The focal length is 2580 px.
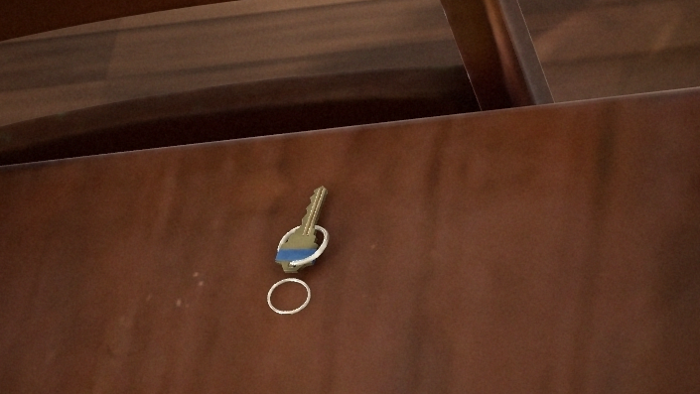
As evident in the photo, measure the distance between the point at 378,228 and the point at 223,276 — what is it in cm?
7.2

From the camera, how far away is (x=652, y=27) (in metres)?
2.146

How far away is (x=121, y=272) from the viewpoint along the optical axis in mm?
1142

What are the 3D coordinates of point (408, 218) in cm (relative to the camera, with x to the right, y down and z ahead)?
(2.5, 0.9, 110.4)

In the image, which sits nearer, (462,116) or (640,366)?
(640,366)

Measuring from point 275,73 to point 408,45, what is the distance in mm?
123

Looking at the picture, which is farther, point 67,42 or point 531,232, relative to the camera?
point 67,42

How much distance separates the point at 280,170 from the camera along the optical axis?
3.760 feet

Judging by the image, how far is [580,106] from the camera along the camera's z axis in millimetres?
1108

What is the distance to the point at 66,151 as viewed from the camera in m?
1.271

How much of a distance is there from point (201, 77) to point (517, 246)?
48.75 inches

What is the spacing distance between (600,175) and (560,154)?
23 mm

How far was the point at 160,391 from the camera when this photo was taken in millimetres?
1093

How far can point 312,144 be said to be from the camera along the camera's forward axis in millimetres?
1149

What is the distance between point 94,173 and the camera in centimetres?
118.5

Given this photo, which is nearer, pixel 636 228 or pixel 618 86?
pixel 636 228

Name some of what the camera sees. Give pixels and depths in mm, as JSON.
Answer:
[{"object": "key", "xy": [307, 251], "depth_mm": 1106}]

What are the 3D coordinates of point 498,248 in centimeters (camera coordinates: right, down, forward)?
(6.2, 2.2, 107.7)
